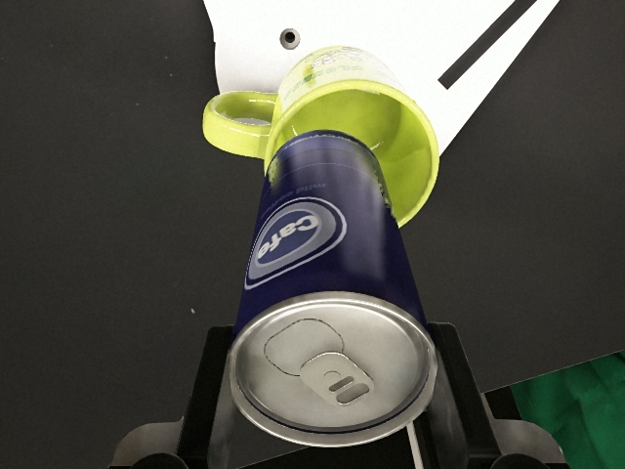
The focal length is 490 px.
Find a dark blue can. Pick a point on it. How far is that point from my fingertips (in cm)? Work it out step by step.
Where the fingertips would meet: at (330, 341), depth ≈ 13.0 cm
Dark blue can: at (312, 290), depth ≈ 10.8 cm
Forward = object depth − fingertip depth = 10.8 − 13.0 = -2.2 cm
Right of the fingertips ≈ -0.5 cm
Down from the fingertips ≈ -1.6 cm
Straight-line distance = √(forward² + right² + down²) = √((-2.2)² + (-0.5)² + (-1.6)²) = 2.8 cm
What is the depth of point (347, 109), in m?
0.311
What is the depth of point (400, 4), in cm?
28.8
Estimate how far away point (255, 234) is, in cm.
15.2
